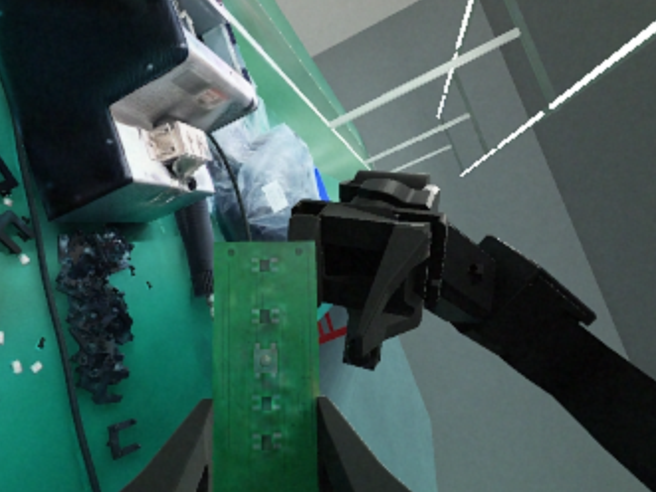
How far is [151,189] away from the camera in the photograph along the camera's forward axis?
290 mm

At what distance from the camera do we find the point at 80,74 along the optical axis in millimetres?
261

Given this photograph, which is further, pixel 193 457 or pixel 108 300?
pixel 108 300

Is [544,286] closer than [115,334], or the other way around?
[115,334]

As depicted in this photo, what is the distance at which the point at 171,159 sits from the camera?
11.84 inches

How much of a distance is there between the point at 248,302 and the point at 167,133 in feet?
0.79

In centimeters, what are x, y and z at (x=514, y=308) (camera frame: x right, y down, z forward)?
(18.8, 6.5, 46.0)

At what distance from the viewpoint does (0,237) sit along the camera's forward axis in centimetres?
23.2

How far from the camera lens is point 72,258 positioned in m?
0.28

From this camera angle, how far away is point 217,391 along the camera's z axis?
0.329ft

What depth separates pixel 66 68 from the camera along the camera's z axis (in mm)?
263

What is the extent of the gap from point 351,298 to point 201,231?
0.22 metres

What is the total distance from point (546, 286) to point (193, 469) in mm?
455

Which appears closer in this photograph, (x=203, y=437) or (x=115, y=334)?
(x=203, y=437)

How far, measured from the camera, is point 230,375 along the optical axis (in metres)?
0.10

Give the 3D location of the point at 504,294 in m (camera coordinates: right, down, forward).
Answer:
(0.178, 0.051, 0.460)

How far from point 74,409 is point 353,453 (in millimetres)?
244
